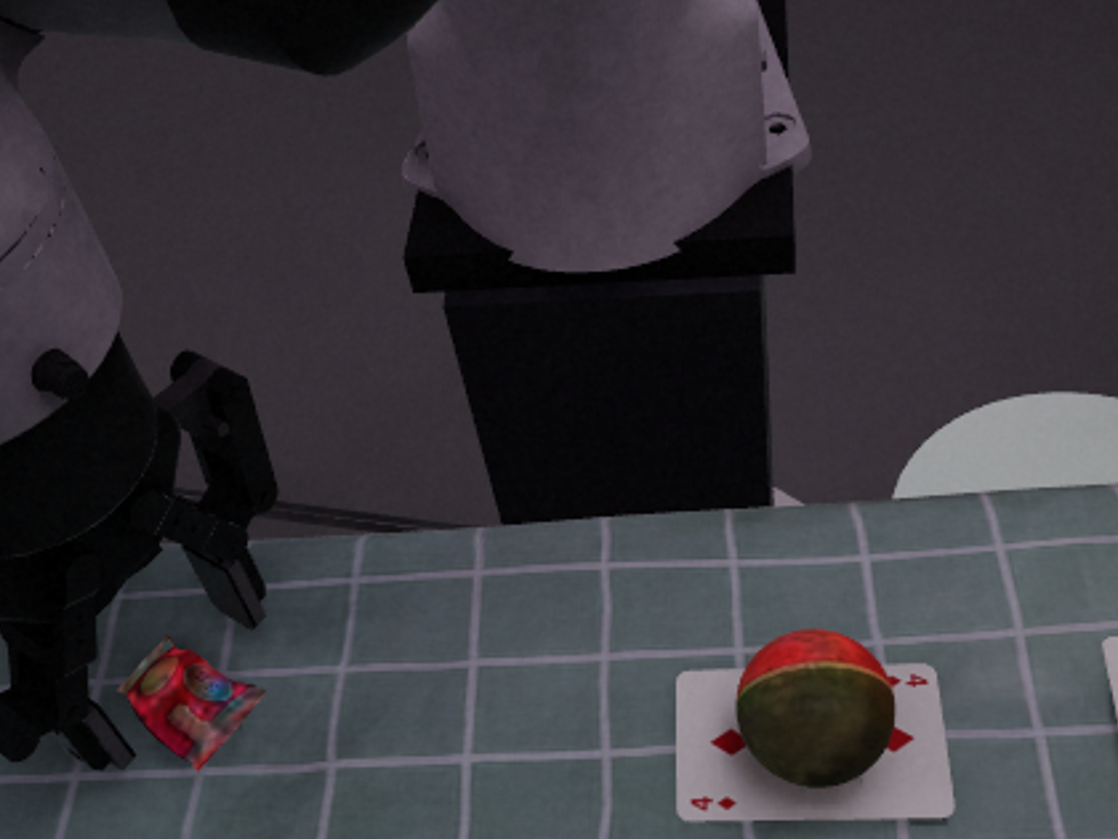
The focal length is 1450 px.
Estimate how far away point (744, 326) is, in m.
0.64
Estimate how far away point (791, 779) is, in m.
0.44
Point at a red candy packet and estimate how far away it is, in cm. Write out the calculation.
Position in the image: (195, 704)
Opposite edges: (154, 735), (212, 667)
Apparent span = √((212 - 154)² + (735 - 667)²) = 89 px
Physical span ≈ 3.1 cm
Depth = focal length · physical span / apparent span = 1450 · 3.1 / 89 = 50.5 cm
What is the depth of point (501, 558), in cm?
54.4
